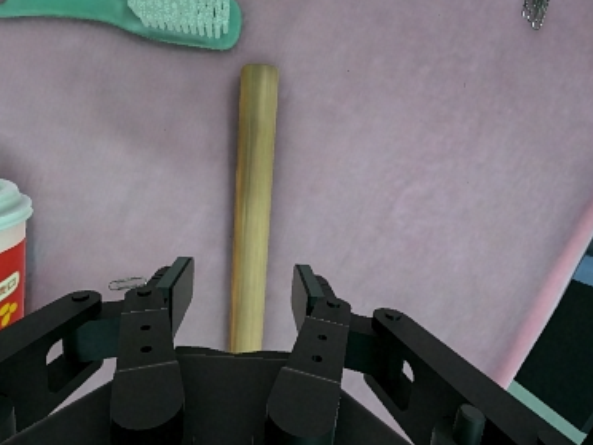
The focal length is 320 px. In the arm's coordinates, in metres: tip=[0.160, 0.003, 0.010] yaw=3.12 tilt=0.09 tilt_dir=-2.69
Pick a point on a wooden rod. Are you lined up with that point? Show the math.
Wooden rod: pixel (244, 246)
Going straight down, the gripper lands at: (238, 242)
Error right in the image ≈ 0.004 m
Error up in the image ≈ -0.002 m
Image right, in the arm's axes = (cos(yaw), sin(yaw)) = (cos(3.12), sin(3.12)) = (-1.000, 0.022)
Image up, in the arm's axes = (-sin(yaw), cos(yaw)) = (-0.022, -1.000)
Move = error right * image right + error up * image up = 0.004 * (-1.000, 0.022) + (-0.002) * (-0.022, -1.000) = (-0.004, 0.002) m
Target = tip + move = (0.160, 0.003) + (-0.004, 0.002) = (0.156, 0.005) m
Length of the move = sqrt((-0.004)^2 + 0.002^2) = 0.004 m
Lined up (within 0.02 m)? 0.004 < 0.02, so yes
